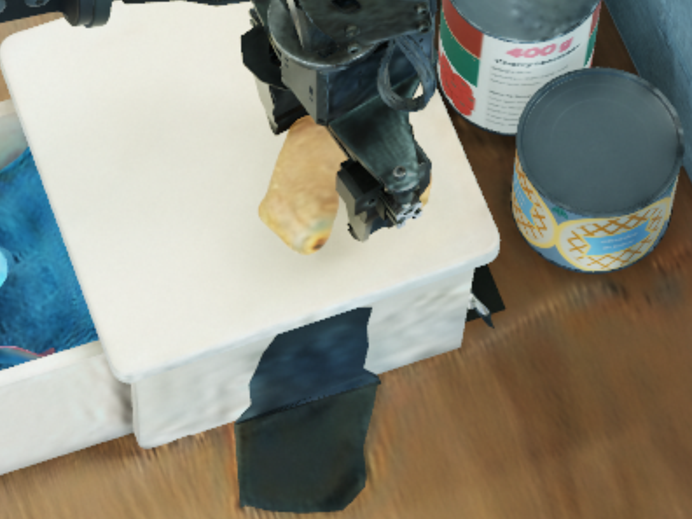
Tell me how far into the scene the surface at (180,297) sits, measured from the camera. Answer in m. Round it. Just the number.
1.2

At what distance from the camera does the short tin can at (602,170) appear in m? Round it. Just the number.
1.3

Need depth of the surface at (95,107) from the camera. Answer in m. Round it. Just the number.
1.2

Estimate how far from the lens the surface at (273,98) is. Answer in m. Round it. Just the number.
1.2

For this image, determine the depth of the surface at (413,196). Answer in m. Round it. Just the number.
1.1

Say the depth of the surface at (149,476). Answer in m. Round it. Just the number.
1.3

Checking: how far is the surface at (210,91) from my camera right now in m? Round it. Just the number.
1.2

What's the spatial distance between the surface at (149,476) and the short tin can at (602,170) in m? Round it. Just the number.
0.2

